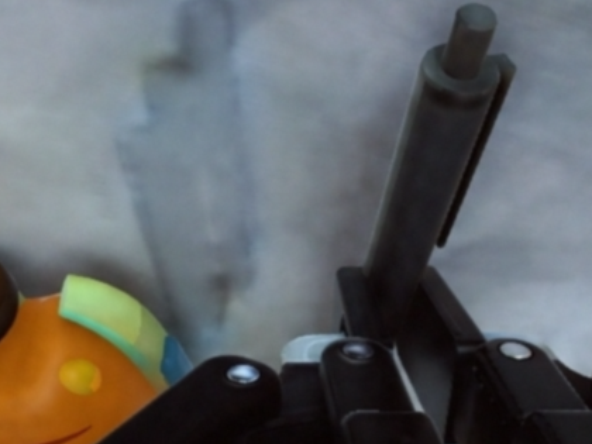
Which of the pen seen at x=439, y=162 or point x=271, y=193 is the shorter distance from the camera? -> pen seen at x=439, y=162
How far is the pen seen at x=439, y=162 located from point x=271, y=193 in cm? Roughly is fine. Number only. -> 6
For this image, determine the depth of point x=207, y=190. Give it in cm. Roughly is fine. Number only. -> 17
Distance, point x=207, y=190 to point x=198, y=13 in cm? Roughly is fine. Number only. -> 5
Which is farther away in this picture, point x=298, y=299 or point x=198, y=13? -> point x=298, y=299
